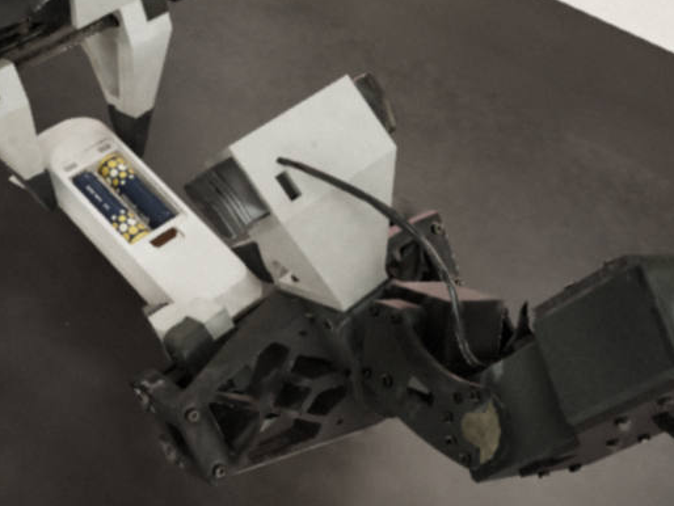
Prompt: Estimate the true distance between the battery located at (146, 211) and point (390, 123). Use cm.
Response: 19.3 centimeters

Prompt: How much distance separates the camera from point (78, 181)? Use cm.
Response: 58.3 centimeters

Prompt: How far does point (433, 304) lie from the point of view of this shot? Use cm.
Response: 41.9 centimeters

Prompt: Check whether the distance from the camera to point (226, 100) exceeds 50 centimeters. Reply YES or NO.
Response: YES

Prompt: Of the two, the battery located at (146, 211) and point (390, 123), which is closest to the camera?
Response: point (390, 123)

Prompt: Which is farther away in this picture, point (173, 67) or point (152, 239)?
Response: point (173, 67)

Prompt: Tell me the distance between point (173, 67) and point (152, 239). Use cm.
Response: 18.0 centimeters

Prompt: Need depth of point (71, 351) from the camera. Use cm.
Response: 59.0 centimeters

